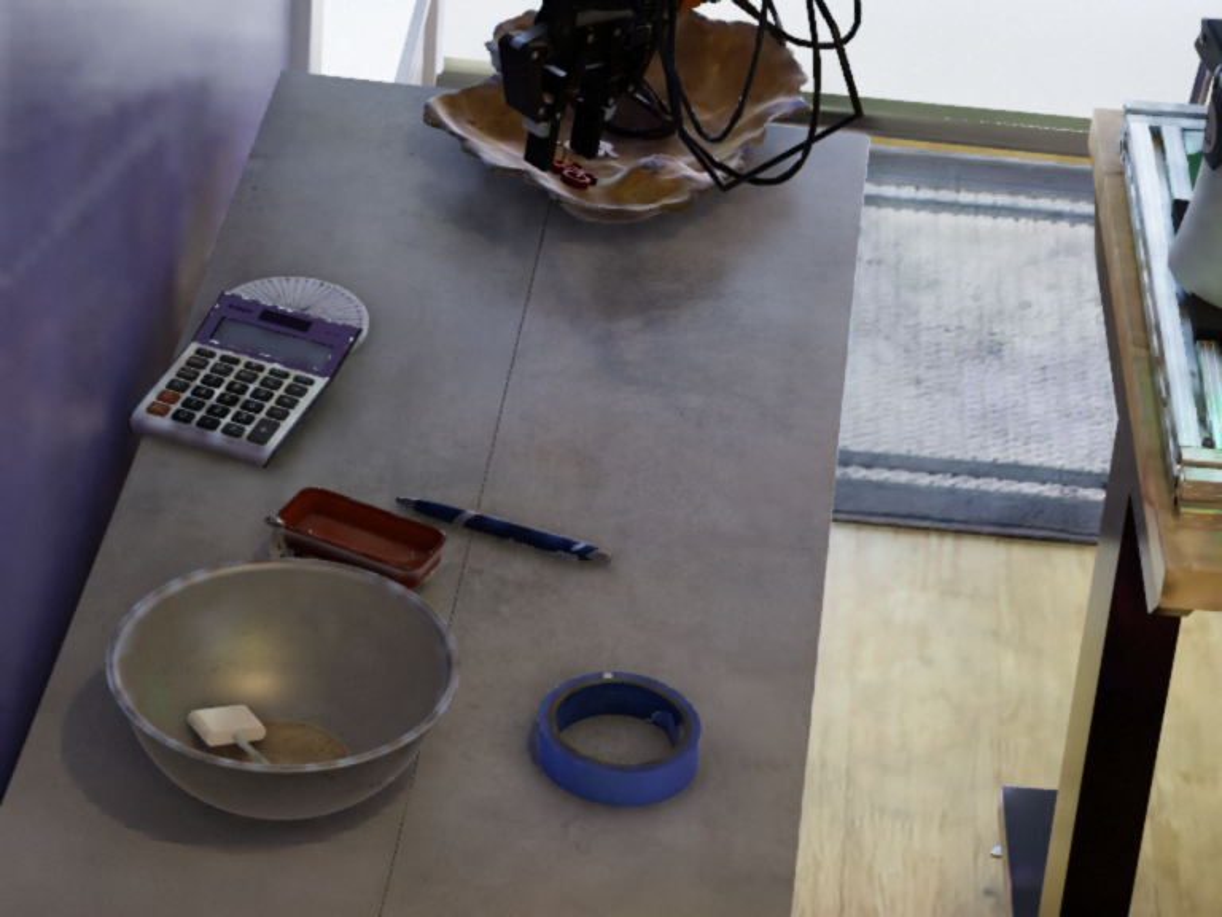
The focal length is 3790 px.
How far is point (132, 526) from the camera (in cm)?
235.2
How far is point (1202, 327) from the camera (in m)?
2.499
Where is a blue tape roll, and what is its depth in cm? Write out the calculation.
Position in the image: (587, 776)
Edge pixels: (537, 733), (699, 745)
Size in the image = sqrt((699 - 537)^2 + (745 - 733)^2) = 162 px
True size ≈ 9.3 cm
Depth = focal length * true size / size in the image = 3790 * 9.3 / 162 = 217.6 cm
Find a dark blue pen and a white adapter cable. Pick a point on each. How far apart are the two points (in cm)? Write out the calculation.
Dark blue pen: pixel (573, 550), depth ≈ 234.8 cm
White adapter cable: pixel (215, 723), depth ≈ 216.4 cm
Offset across the image ≈ 22.3 cm
Depth offset = 234.8 - 216.4 = 18.4 cm
Distance = sqrt(offset across the image^2 + depth offset^2) = sqrt(22.3^2 + 18.4^2) = 28.9 cm
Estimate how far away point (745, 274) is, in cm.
265.3
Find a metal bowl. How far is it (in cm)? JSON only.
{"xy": [342, 702], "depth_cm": 220.2}
